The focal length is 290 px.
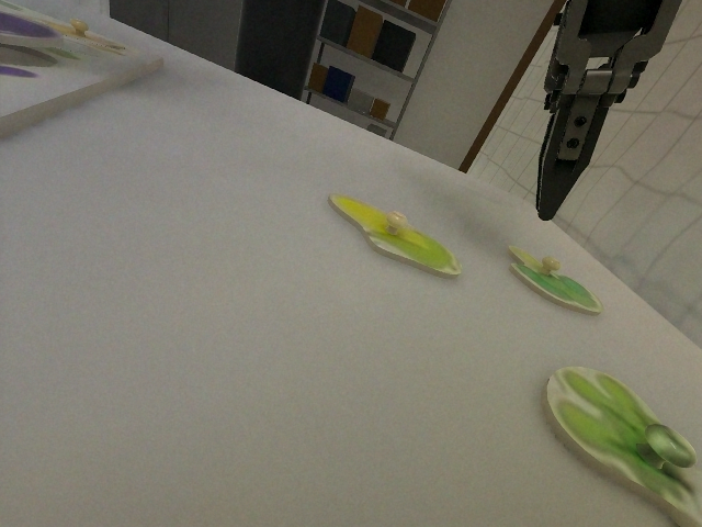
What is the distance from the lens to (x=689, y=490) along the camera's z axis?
0.085 meters

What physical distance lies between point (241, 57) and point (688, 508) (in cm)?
65.6

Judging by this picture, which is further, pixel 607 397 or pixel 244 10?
pixel 244 10

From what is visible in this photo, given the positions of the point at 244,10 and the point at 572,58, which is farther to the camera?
the point at 244,10

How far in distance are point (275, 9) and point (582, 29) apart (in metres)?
0.485

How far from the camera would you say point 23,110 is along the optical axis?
0.382 ft

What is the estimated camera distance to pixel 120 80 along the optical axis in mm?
202

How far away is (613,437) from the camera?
0.091 metres

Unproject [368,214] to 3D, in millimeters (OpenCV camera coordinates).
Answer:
(10, -28, 167)

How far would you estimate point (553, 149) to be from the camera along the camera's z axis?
0.512ft

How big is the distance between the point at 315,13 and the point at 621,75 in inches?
20.41

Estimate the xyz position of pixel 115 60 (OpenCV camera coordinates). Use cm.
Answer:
(-18.0, -15.5, 22.4)

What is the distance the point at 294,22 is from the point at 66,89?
44.5 cm

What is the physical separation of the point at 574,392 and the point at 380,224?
0.355ft

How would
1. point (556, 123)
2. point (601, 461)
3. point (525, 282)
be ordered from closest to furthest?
1. point (601, 461)
2. point (556, 123)
3. point (525, 282)

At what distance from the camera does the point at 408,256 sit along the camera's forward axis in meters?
0.142

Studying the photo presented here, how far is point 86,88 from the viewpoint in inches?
6.30

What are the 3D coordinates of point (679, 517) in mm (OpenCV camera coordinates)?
(88, 68, 78)

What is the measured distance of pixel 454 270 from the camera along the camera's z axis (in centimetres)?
14.8

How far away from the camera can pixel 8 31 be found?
148mm

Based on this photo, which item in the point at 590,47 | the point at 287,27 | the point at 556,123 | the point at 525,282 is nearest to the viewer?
the point at 590,47

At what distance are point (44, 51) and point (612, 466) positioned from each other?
0.339 meters

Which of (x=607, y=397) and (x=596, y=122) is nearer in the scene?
(x=607, y=397)
